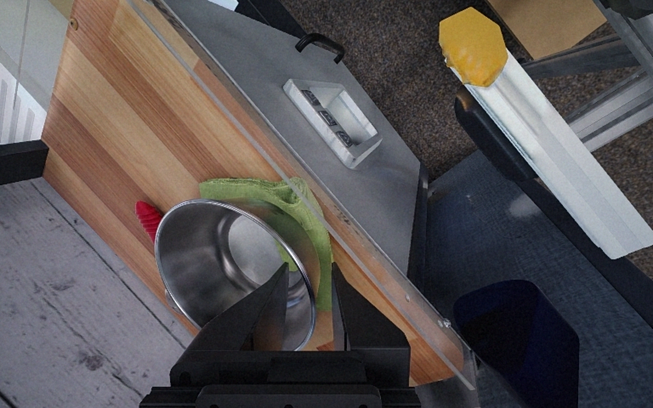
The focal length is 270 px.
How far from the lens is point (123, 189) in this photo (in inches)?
9.96

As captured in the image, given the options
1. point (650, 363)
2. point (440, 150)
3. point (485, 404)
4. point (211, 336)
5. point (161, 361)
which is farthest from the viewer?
point (440, 150)

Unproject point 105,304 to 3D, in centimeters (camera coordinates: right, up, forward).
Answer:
(-22.0, -10.0, 26.6)

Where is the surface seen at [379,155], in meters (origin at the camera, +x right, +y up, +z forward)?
(0.080, 0.074, 0.404)

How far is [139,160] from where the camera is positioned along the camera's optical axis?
0.761 feet

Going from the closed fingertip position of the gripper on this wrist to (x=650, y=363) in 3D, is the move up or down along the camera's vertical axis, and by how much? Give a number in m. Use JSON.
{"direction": "down", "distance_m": 0.049}

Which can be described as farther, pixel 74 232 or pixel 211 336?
pixel 74 232

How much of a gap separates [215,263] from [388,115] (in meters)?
0.556

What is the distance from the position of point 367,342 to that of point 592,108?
6.40 inches

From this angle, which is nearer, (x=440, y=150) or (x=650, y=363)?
(x=650, y=363)

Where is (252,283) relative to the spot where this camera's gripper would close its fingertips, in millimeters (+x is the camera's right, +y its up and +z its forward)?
(-51, -24, 56)

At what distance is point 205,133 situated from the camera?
198mm

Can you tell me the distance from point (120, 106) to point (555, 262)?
1.316 ft

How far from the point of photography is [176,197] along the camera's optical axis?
0.764ft

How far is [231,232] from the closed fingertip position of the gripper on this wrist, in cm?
8.0

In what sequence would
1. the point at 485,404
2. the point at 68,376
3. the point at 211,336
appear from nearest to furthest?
1. the point at 211,336
2. the point at 485,404
3. the point at 68,376

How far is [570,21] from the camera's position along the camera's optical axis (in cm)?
36.4

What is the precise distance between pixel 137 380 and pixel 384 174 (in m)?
0.349

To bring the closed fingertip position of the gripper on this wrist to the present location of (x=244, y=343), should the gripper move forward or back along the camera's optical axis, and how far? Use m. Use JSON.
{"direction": "back", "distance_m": 0.076}

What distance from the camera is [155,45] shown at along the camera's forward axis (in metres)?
0.185

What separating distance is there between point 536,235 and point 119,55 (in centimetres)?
41.5

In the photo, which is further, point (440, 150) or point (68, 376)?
point (440, 150)

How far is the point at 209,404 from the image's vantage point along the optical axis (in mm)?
72

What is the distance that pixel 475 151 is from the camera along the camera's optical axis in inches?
23.86

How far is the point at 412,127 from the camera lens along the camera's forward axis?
0.637 metres

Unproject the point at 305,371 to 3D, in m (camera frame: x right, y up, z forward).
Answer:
(-0.006, -0.050, 0.081)

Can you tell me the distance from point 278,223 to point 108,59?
0.190 meters
